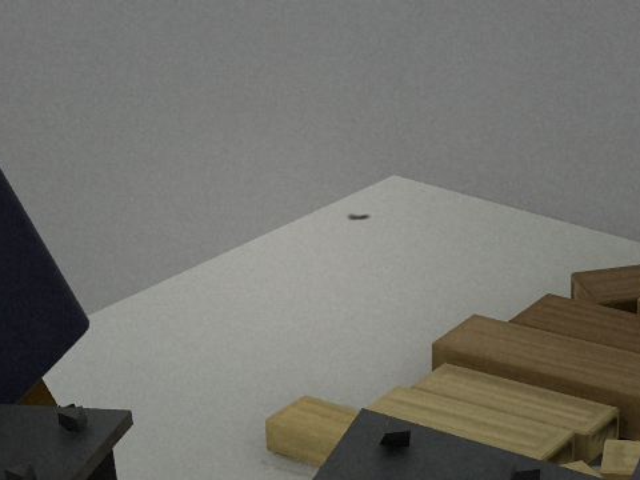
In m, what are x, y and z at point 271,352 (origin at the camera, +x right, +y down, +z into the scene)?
(-0.013, 0.031, 0.679)

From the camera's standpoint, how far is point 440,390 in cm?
63.4

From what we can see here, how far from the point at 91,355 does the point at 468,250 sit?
0.126m

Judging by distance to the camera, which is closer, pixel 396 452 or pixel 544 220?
pixel 396 452

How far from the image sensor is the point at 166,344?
0.686 meters

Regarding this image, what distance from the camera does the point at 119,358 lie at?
678 millimetres

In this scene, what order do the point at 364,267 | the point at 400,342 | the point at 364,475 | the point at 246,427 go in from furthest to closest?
the point at 364,267
the point at 400,342
the point at 246,427
the point at 364,475

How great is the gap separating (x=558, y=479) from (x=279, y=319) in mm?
406

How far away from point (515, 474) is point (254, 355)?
15.30 inches

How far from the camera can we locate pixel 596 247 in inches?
29.23

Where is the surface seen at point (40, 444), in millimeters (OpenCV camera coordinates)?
(-35, 25, 312)

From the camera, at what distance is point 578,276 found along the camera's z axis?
68.9 cm

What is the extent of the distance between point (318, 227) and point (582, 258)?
3.24 inches

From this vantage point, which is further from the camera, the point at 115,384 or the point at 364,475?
the point at 115,384

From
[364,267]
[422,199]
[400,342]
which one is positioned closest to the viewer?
[400,342]

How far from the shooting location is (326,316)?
0.701 metres

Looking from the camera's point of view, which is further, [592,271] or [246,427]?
[592,271]

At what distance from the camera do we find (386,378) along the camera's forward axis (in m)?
0.663

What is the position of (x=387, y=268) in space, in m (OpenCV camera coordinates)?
(0.020, 0.008, 0.731)

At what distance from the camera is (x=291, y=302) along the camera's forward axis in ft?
2.331

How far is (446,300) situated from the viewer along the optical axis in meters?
0.709

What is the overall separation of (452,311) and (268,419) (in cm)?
9.8
